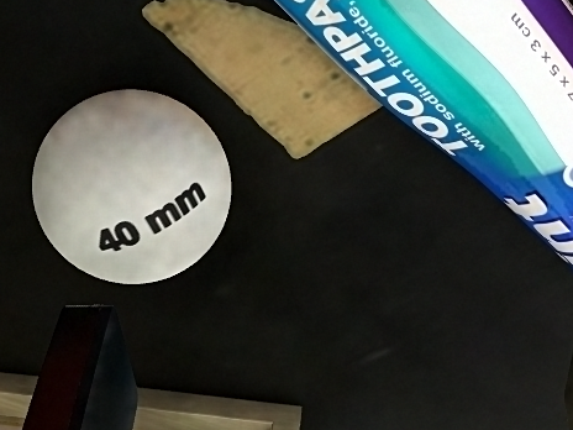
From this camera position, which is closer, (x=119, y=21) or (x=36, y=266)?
(x=119, y=21)

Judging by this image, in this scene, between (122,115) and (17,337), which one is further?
(17,337)

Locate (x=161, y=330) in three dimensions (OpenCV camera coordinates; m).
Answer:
(-0.034, 0.031, 0.264)

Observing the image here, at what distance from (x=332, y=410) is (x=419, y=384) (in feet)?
0.09

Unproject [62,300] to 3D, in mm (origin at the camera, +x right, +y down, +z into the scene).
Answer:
(-59, 23, 259)

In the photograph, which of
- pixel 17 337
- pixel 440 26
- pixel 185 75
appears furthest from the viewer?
pixel 17 337

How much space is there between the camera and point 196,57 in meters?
0.20

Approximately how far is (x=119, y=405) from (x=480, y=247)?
0.407 feet

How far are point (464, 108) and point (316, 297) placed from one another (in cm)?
8.9

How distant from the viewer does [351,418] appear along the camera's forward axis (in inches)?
11.17

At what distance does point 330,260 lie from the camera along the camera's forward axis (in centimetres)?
24.2

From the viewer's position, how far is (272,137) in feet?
0.71

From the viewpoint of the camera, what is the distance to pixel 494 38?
16.7cm

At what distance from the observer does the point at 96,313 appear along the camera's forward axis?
0.429 ft

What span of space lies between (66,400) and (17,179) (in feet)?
0.40

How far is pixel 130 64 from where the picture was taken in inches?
8.20

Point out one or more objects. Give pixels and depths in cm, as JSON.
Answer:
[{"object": "small beige scrap", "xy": [264, 71], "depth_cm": 20.6}, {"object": "white ball", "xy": [147, 202], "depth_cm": 18.5}]

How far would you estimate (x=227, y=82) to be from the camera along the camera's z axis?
0.685ft
